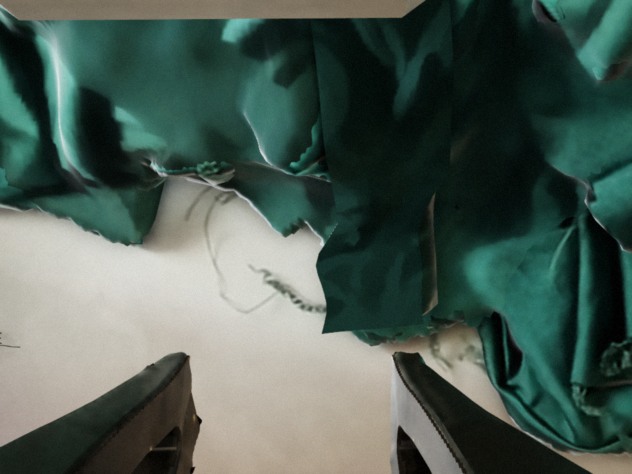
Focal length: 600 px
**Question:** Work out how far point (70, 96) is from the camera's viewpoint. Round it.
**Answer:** Approximately 17 centimetres

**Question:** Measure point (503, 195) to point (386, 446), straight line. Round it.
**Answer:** Approximately 10 centimetres

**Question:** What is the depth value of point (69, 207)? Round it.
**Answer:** Approximately 21 centimetres

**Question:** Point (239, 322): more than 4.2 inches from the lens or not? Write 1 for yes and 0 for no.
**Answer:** 1

